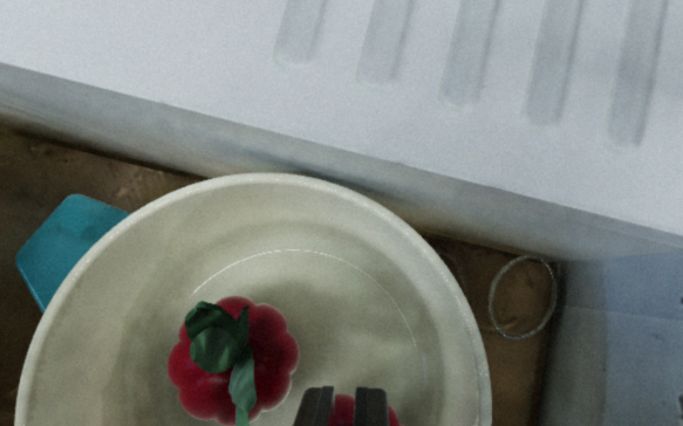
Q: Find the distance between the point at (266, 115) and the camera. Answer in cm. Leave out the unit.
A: 10.1
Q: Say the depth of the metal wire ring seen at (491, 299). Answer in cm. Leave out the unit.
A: 18.3
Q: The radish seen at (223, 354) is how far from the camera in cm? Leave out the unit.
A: 10.4
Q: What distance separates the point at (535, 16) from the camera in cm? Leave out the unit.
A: 10.3
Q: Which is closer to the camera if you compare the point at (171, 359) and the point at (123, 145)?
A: point at (171, 359)
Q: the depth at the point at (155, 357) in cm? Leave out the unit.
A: 18.1
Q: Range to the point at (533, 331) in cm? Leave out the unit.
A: 18.0
